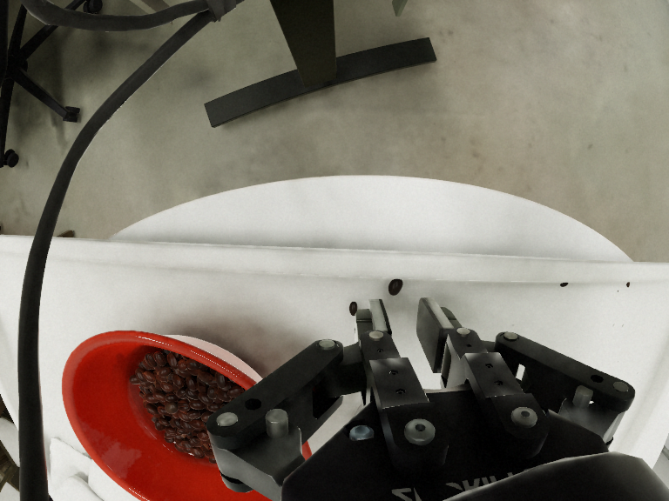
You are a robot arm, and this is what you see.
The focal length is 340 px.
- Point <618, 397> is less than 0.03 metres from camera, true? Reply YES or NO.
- NO
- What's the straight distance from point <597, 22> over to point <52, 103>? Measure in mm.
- Best guess: 1839 millimetres.
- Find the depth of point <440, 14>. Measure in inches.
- The depth is 30.1 inches.
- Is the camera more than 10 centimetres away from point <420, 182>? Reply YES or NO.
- YES
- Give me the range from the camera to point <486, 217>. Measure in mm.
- Point <486, 217> sits about 179 millimetres away.
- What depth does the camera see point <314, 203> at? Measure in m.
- That's 0.179 metres.
